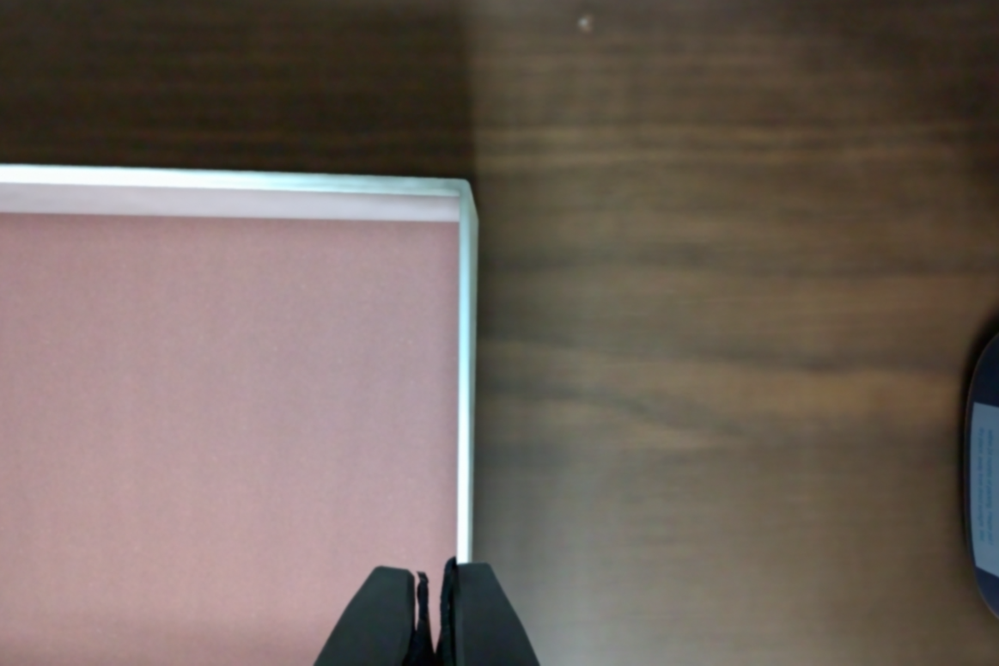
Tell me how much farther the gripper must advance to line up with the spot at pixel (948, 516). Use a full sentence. Projected onto the approach axis, the distance from the fingertips to the spot at pixel (948, 516) comes to 12.6 centimeters.
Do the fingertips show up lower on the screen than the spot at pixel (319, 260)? Yes.
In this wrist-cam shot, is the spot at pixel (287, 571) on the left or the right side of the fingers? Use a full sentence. Relative to my fingers, the spot at pixel (287, 571) is on my left.
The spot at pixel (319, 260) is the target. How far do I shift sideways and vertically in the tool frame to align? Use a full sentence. Aligning the claw with the spot at pixel (319, 260) in the gripper's frame takes 3.5 centimeters left and 3.0 centimeters down.
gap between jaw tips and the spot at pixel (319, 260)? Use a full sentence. The spot at pixel (319, 260) sits 16.6 centimeters from the gripper's fingertips.
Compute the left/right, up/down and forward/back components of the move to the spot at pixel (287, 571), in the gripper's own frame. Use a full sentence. In the end effector's own frame, reaching the spot at pixel (287, 571) takes a move of 4.6 centimeters left, 10.8 centimeters down and 12.4 centimeters forward.
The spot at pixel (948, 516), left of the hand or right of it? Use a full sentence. For alignment with the spot at pixel (948, 516), the direction of travel is right.
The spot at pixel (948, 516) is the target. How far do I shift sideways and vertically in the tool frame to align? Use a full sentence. To center the spot at pixel (948, 516) on the tool axis, the gripper moves 13.9 centimeters right and 9.6 centimeters down.
